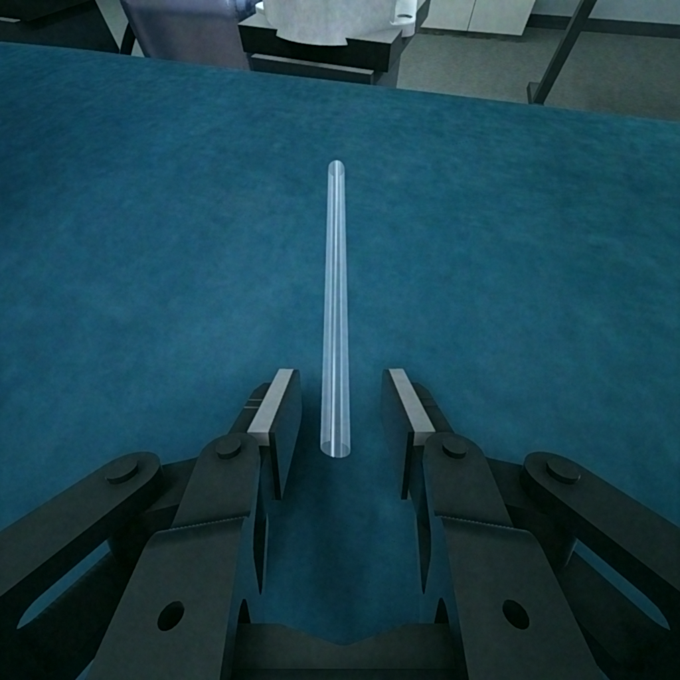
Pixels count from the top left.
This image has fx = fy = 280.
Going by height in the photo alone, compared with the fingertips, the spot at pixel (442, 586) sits lower.
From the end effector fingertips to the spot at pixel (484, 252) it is 0.124m.
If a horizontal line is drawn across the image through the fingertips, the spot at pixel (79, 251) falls above it.
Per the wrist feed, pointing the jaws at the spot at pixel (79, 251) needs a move up.
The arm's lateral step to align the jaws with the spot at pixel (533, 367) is 0.086m to the right.
